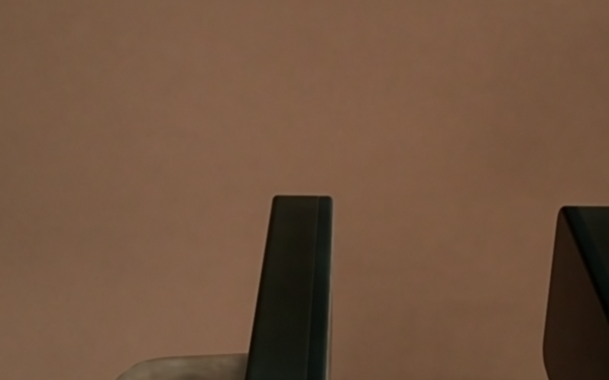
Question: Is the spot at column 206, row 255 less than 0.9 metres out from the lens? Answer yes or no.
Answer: Yes.

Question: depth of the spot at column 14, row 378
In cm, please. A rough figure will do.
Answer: ~41 centimetres.

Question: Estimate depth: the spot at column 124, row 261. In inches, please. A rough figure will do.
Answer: ~15 inches.

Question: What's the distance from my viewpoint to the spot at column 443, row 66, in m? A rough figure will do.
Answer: ~0.35 metres.

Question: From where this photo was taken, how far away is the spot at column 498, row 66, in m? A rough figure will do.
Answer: ~0.35 metres.

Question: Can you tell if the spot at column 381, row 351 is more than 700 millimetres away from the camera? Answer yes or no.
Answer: No.

